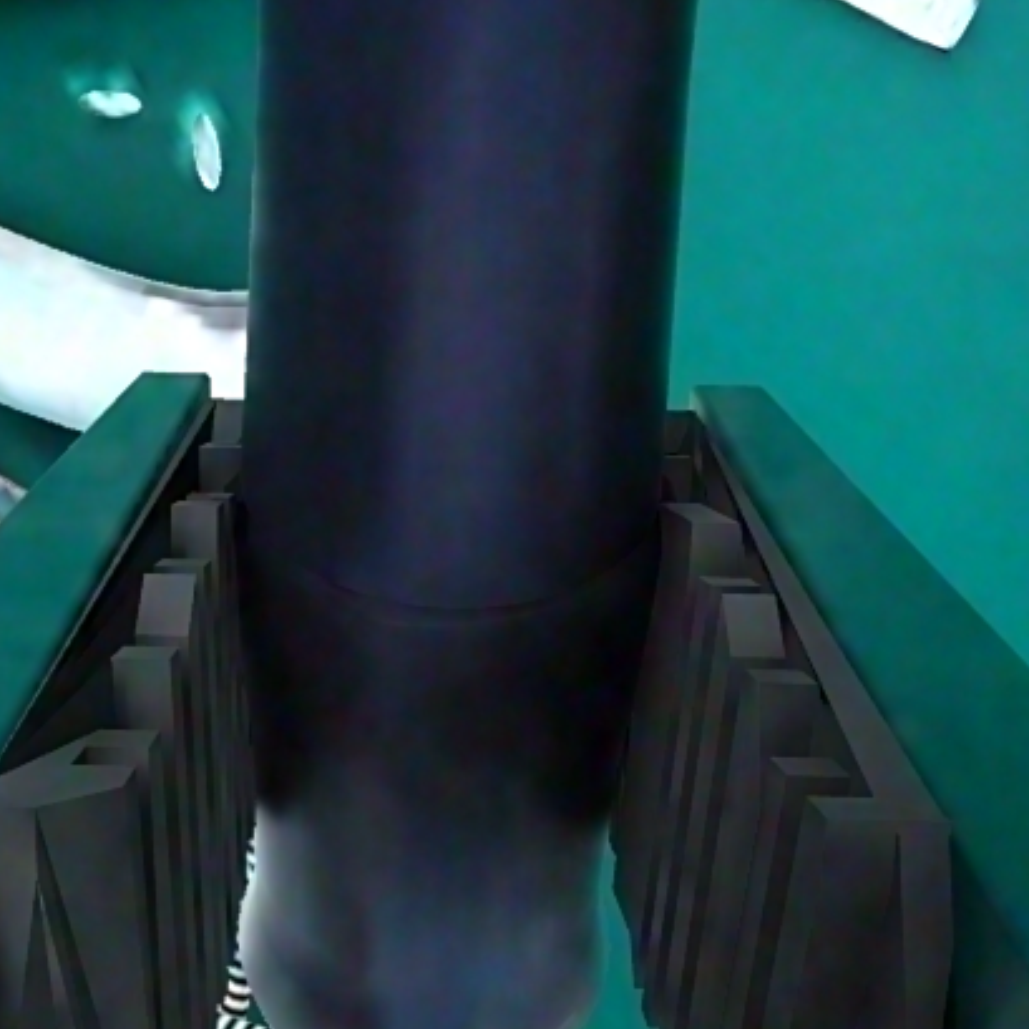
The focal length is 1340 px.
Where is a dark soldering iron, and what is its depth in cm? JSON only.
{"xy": [446, 715], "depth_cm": 6.1}
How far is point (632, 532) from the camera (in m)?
0.060
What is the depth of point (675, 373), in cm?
18.1
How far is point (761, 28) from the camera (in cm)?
17.2
